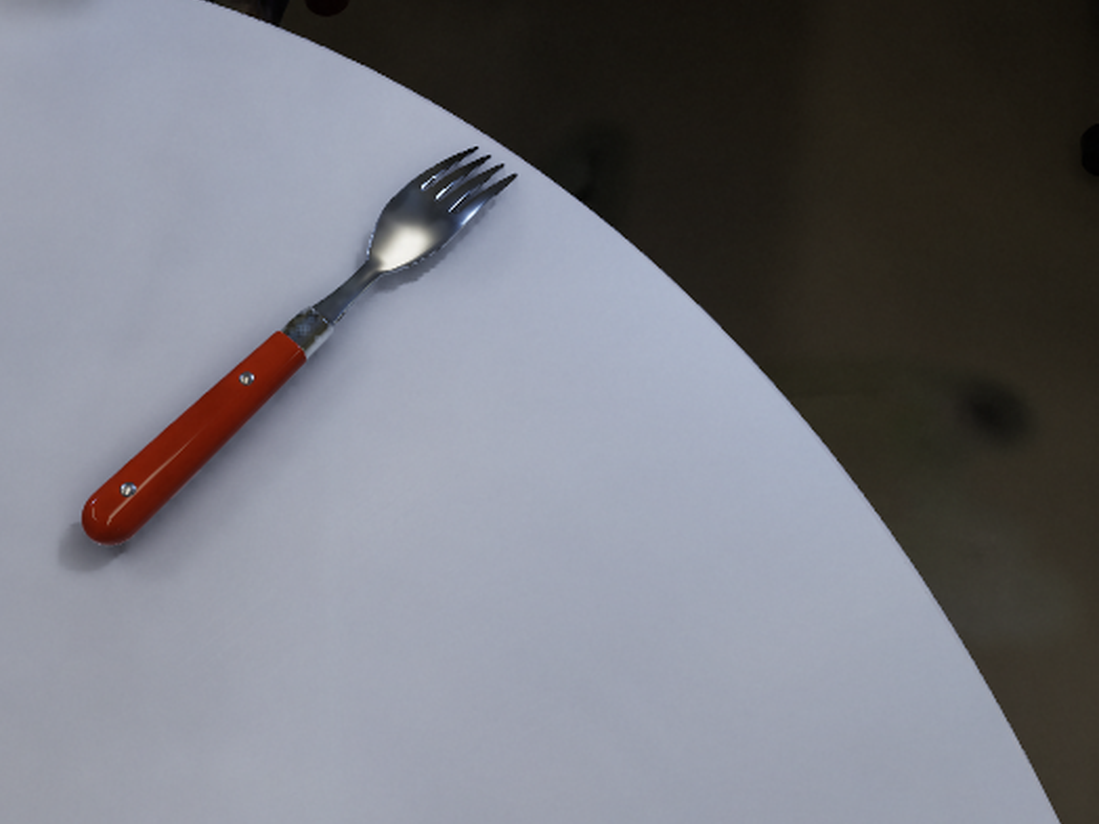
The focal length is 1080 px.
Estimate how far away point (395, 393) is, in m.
0.357
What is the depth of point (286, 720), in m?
0.310
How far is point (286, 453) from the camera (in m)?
0.346
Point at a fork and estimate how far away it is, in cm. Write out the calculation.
Pixel: (231, 401)
Edges: (90, 537), (487, 155)
Apparent size = sqrt((487 - 90)**2 + (537 - 155)**2) = 551 px
True size ~ 18.9 cm
Depth = focal length * true size / apparent size = 1080 * 18.9 / 551 = 37.0 cm
